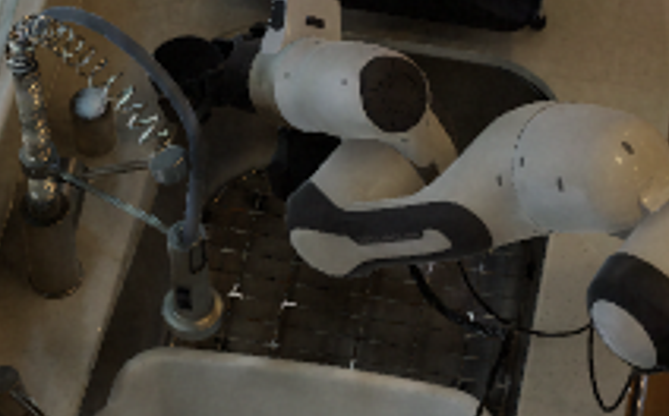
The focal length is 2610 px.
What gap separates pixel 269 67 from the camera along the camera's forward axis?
94.09 inches

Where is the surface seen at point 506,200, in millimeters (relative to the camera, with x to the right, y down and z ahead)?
(143, -7, 2173)

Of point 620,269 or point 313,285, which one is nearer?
point 620,269

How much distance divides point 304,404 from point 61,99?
0.404 metres

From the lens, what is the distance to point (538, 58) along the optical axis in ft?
8.748

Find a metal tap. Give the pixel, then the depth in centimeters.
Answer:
[45, 228], 240.6 centimeters

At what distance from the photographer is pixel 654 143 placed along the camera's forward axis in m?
2.097

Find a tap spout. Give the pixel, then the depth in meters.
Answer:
(187,319), 2.260 meters

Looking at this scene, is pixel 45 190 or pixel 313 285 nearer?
pixel 45 190

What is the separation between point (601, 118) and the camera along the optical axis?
210.8 centimetres

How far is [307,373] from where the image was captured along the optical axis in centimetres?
249.6

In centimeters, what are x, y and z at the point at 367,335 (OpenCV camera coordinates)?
(3.5, 13.5, 276.3)

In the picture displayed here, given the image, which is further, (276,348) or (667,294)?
(276,348)

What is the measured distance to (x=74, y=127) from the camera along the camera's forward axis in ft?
8.419

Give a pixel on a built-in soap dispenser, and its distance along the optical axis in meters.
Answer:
[7, 398], 2.365 meters

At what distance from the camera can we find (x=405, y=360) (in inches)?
108.06

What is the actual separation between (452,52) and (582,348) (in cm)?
38.0

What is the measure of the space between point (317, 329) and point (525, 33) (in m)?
0.386

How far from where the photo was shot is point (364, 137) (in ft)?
7.634

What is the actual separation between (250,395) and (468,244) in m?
0.405
